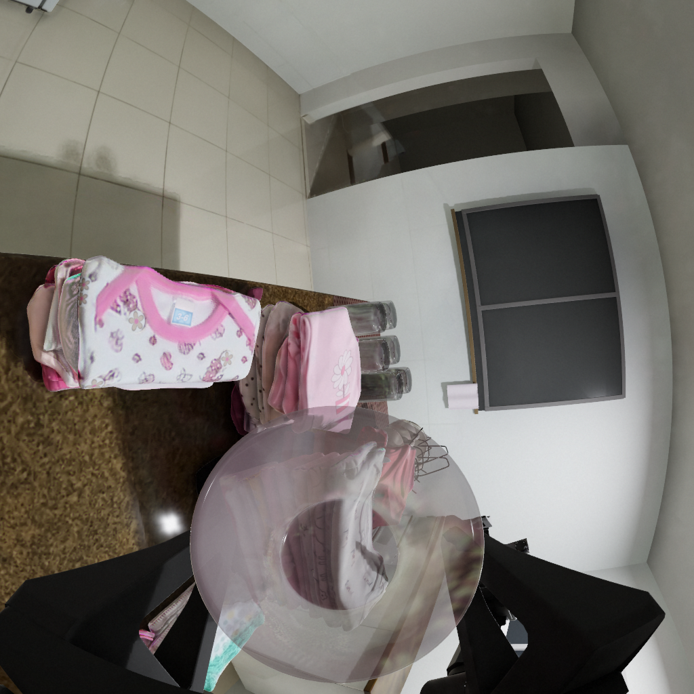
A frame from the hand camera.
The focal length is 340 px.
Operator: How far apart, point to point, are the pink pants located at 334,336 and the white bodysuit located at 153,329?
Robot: 23.4 cm
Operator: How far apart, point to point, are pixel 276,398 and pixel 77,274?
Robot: 27.1 cm
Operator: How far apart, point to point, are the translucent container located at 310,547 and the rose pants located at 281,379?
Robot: 27.2 cm
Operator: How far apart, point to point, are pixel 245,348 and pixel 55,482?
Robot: 24.6 cm
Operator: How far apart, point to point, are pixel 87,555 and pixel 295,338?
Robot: 35.1 cm
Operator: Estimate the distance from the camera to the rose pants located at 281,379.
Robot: 41.9 cm
